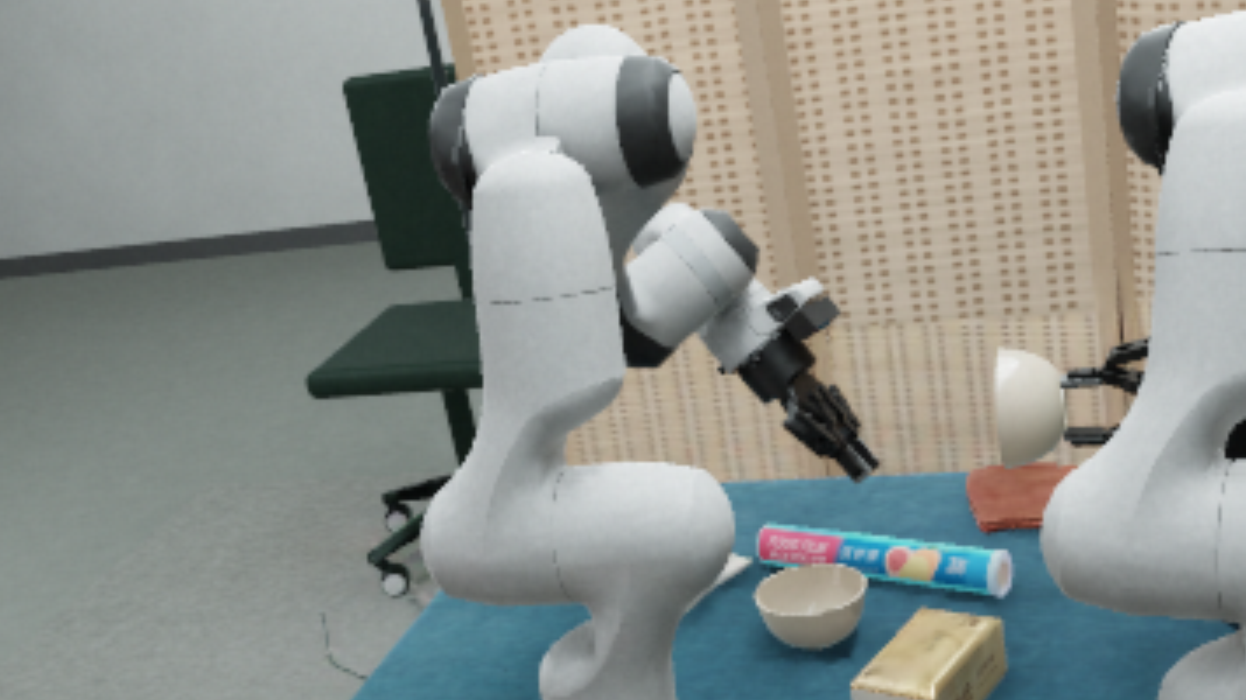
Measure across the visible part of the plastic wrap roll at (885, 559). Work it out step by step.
Real span ≈ 30.1 cm
Edges: (756, 544), (1010, 574)
Span in pixels = sqrt((1010 - 756)^2 + (574 - 544)^2) = 256 px
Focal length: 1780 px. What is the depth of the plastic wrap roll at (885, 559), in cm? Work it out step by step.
Distance = focal length * real span / span in pixels = 1780 * 30.1 / 256 = 209.3 cm
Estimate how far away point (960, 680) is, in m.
1.693
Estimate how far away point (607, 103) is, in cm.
137.5
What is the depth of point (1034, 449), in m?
1.715
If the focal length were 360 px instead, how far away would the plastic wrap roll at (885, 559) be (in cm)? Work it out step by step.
Distance = focal length * real span / span in pixels = 360 * 30.1 / 256 = 42.3 cm
